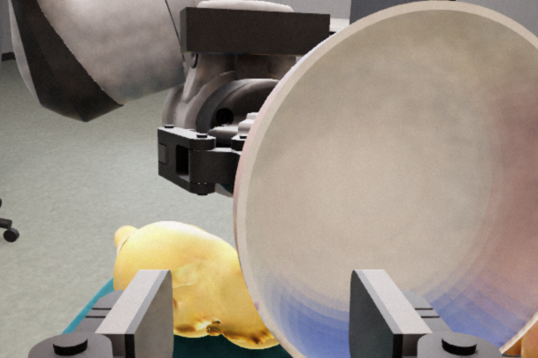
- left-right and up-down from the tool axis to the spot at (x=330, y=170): Right: 2.6 cm, then up: 2.2 cm.
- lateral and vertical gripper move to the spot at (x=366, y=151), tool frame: Right: 4.0 cm, then up: 2.8 cm.
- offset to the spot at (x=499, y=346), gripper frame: Right: 8.2 cm, then down: 3.6 cm, then forward: 5.9 cm.
